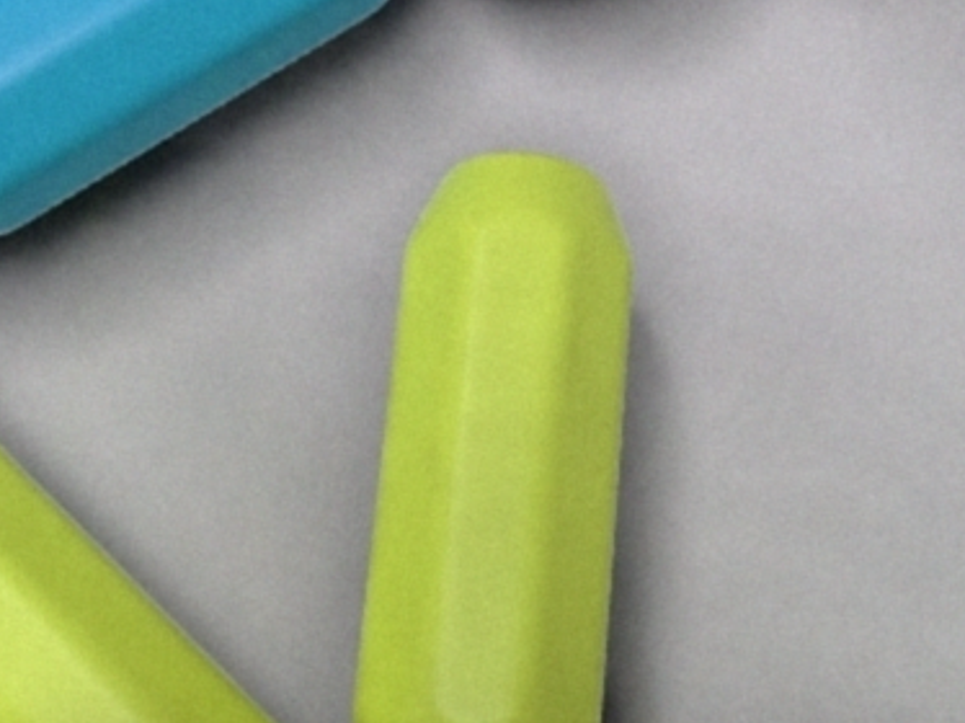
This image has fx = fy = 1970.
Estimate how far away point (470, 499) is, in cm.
14.3
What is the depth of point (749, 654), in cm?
16.6
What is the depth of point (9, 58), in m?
0.156
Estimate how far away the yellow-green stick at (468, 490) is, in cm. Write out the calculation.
True size ~ 1.8 cm
Edge pixels: (379, 481), (616, 507)
Apparent size = sqrt((616 - 379)**2 + (507 - 481)**2) = 238 px
Depth = focal length * true size / apparent size = 1970 * 1.8 / 238 = 14.9 cm
